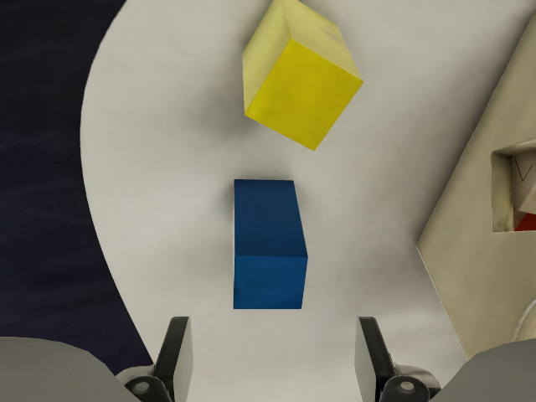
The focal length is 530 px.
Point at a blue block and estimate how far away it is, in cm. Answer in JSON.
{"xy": [258, 233], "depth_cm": 22.0}
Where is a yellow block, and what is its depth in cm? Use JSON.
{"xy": [289, 100], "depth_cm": 16.9}
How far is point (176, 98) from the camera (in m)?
0.23
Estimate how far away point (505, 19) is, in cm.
22.0
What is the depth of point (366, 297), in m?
0.30
